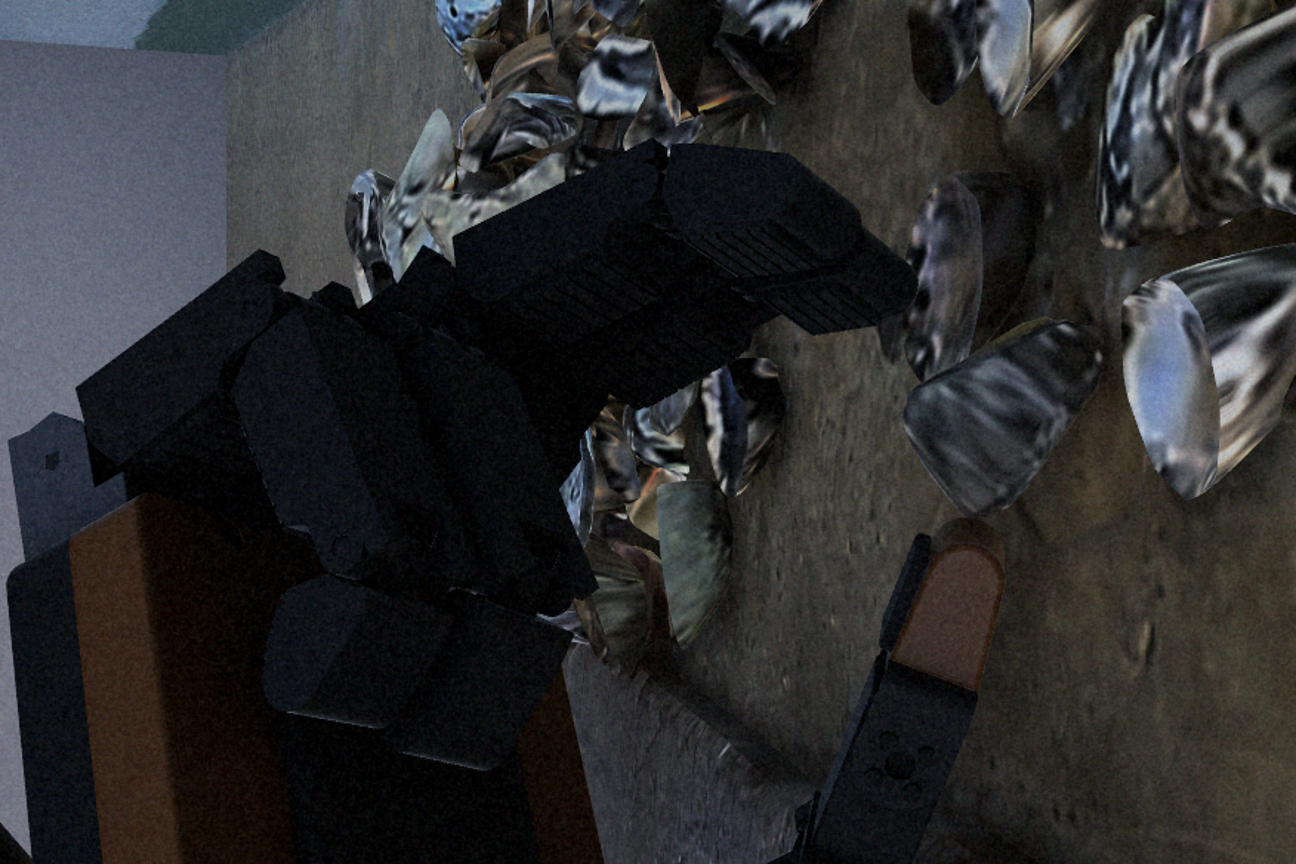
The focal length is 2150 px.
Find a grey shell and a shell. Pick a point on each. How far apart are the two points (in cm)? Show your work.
Grey shell: at (1002, 400), depth ≈ 43.6 cm
Shell: at (525, 120), depth ≈ 77.1 cm
Offset across the image ≈ 17.3 cm
Depth offset = 77.1 - 43.6 = 33.5 cm
Total distance = √(offset across the image² + depth offset²) = √(17.3² + 33.5²) = 37.7 cm
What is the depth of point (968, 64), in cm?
47.9
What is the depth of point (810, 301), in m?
0.436
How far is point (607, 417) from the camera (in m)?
0.754
